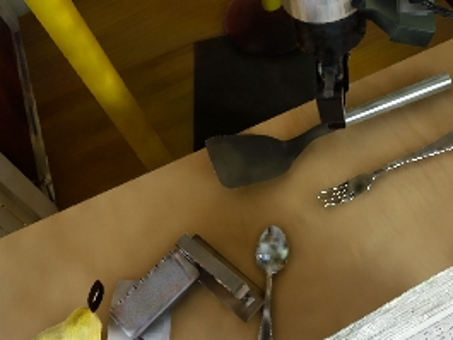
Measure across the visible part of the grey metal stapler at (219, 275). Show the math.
Physical size ≈ 13.4 cm
Opposite edges: (179, 238), (257, 310)
Apparent size = √((257 − 179)² + (310 − 238)²) = 106 px
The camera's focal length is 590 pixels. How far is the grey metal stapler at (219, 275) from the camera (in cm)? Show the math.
Distance from the camera = focal length × physical size / apparent size = 590 × 13.4 / 106 = 74.6 cm
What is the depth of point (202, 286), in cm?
76.2
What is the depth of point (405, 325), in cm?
50.9
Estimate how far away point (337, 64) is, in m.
0.62
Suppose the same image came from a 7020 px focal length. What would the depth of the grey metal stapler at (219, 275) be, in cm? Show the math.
Distance from the camera = focal length × physical size / apparent size = 7020 × 13.4 / 106 = 887.4 cm
